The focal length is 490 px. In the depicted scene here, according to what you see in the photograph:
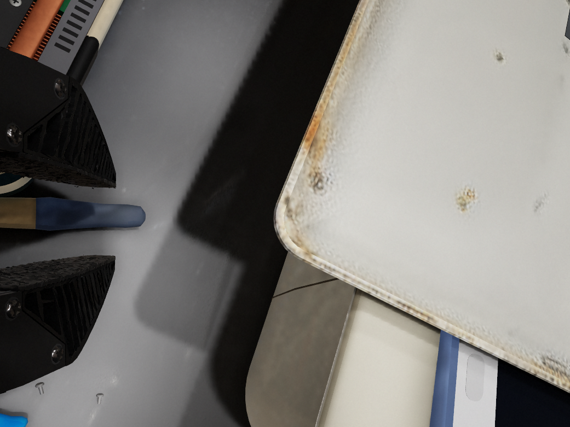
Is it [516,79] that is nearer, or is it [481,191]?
[481,191]

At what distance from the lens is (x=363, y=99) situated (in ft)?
0.504

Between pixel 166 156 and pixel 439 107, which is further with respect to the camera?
pixel 166 156

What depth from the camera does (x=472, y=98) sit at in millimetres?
174

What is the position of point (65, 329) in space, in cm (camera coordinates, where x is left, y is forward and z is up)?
(6.4, 14.6, -3.4)

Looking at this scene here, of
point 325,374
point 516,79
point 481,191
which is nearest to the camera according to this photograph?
point 325,374

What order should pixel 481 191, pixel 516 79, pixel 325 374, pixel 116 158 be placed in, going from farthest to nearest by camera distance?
pixel 116 158 → pixel 516 79 → pixel 481 191 → pixel 325 374

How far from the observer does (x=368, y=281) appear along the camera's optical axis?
0.134m

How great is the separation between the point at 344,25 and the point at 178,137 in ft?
0.440

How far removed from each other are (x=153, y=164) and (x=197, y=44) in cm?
7.1

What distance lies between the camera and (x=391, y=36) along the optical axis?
6.49 inches

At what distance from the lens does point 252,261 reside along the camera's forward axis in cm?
25.4

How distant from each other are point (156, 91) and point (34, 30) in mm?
59

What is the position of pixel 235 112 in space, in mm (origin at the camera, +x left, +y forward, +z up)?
(26, 267, 54)

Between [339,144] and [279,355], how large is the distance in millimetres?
84

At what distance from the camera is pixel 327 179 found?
14.1cm

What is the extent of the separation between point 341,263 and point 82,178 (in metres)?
0.090

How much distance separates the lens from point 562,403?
15.9 centimetres

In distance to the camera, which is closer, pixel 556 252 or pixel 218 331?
pixel 556 252

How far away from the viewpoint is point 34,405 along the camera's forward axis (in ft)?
0.664

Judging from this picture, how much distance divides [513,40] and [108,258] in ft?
0.569

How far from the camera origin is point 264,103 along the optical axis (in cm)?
27.6

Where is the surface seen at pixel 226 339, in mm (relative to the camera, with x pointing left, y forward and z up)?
(28, 241, -62)
